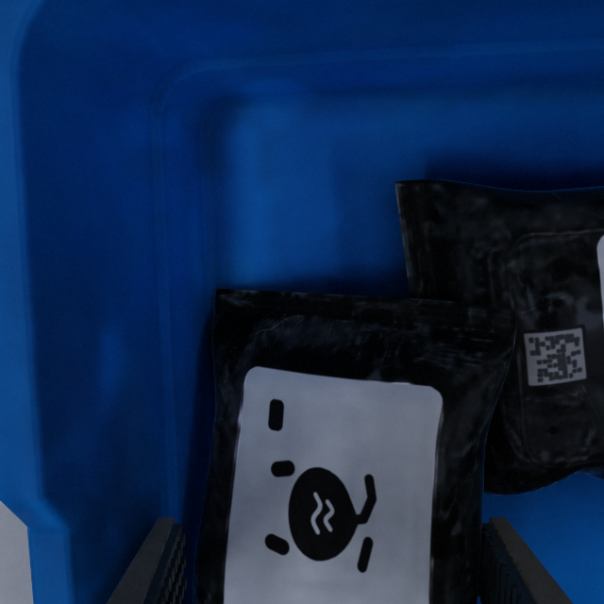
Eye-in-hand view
the black packet near (x=394, y=506) depth from viewpoint (centimetres) = 16.6
distant one of the spot at pixel (x=456, y=397), the spot at pixel (x=256, y=101) = spot at pixel (x=256, y=101)
the spot at pixel (x=450, y=513) z-depth (centimetres) = 16.3
the spot at pixel (x=249, y=94) distance from viewpoint (centimetres) = 19.8
